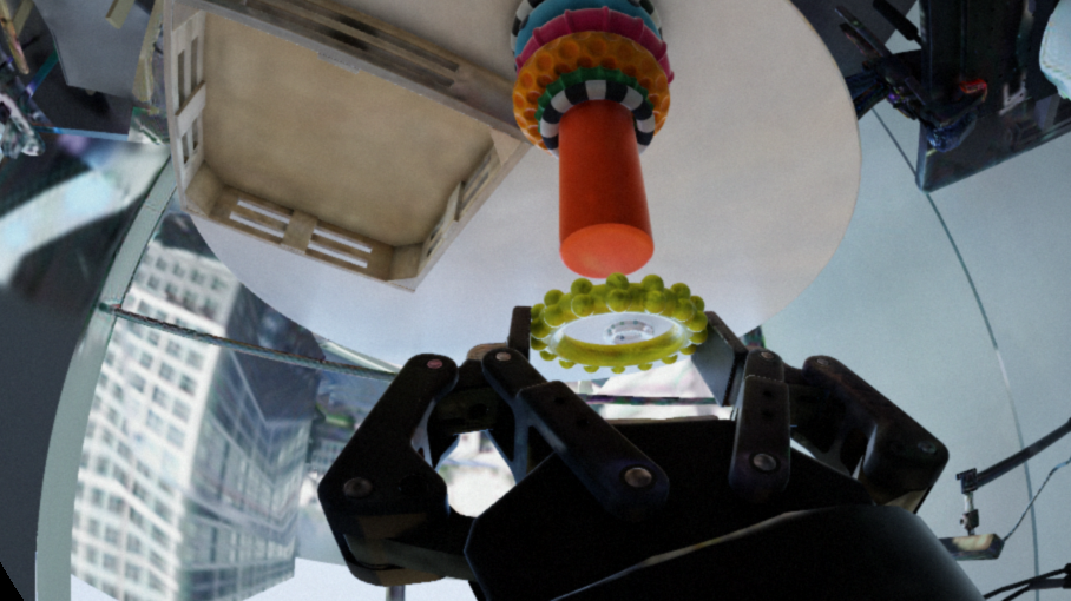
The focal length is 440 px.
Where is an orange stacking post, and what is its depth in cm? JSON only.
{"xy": [619, 207], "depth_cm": 16.8}
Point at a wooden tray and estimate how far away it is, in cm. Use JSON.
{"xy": [422, 111], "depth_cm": 34.1}
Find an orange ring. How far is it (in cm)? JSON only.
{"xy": [637, 61], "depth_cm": 20.4}
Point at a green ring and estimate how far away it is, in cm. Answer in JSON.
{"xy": [552, 92], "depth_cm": 21.0}
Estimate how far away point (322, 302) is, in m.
0.65
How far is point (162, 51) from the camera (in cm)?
87.2
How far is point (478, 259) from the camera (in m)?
0.53
